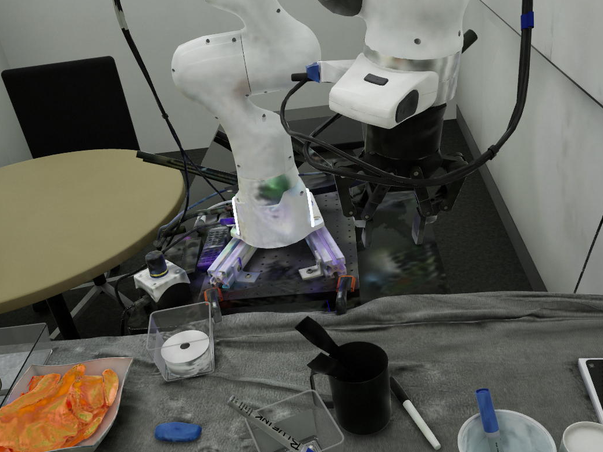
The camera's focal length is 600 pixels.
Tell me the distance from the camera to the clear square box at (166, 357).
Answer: 93.0 cm
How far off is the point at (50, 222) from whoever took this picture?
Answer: 157.8 cm
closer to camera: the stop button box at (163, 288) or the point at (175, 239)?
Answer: The stop button box at (163, 288)
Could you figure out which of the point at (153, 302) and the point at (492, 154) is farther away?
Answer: The point at (153, 302)
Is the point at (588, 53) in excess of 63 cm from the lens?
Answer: Yes
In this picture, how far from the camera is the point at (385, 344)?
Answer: 97.3 cm
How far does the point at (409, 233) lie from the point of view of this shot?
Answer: 128.0 cm
